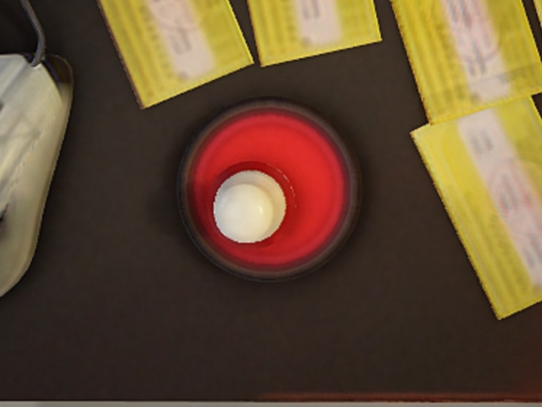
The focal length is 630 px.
distance the dark mouse mat at (103, 272) to the surface at (193, 92): 3.5 inches
distance the surface at (513, 244) to the surface at (208, 308): 5.4 inches
distance the surface at (417, 45) to the surface at (182, 310): 6.1 inches
distance the surface at (148, 117) to the surface at (48, 234): 2.7 inches
the dark mouse mat at (103, 272) distance to camera: 11.4 inches
the surface at (513, 244) camera range: 10.8 inches
